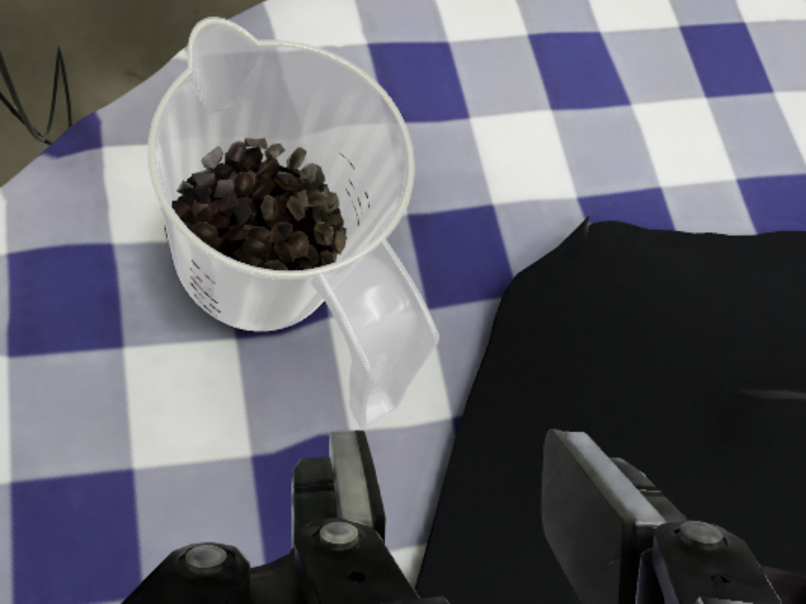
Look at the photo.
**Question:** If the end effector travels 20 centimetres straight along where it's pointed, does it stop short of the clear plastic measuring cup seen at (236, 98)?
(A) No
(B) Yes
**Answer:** (A)

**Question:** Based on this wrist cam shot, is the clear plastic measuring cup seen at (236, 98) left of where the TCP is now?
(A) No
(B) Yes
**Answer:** (B)

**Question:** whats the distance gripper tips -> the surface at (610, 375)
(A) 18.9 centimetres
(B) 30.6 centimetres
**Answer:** (A)

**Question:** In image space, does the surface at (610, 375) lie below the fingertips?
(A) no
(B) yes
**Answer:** (A)

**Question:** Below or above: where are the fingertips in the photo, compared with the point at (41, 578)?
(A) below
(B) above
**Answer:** (B)

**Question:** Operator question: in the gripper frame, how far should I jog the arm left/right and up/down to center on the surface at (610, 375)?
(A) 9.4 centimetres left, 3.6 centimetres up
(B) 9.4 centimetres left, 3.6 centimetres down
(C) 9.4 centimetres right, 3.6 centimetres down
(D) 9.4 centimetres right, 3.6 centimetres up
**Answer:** (C)

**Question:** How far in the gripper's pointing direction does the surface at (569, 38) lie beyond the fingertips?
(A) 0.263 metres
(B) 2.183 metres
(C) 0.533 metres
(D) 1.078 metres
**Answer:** (A)

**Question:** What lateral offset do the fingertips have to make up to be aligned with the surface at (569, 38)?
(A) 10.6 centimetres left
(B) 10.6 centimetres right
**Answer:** (B)

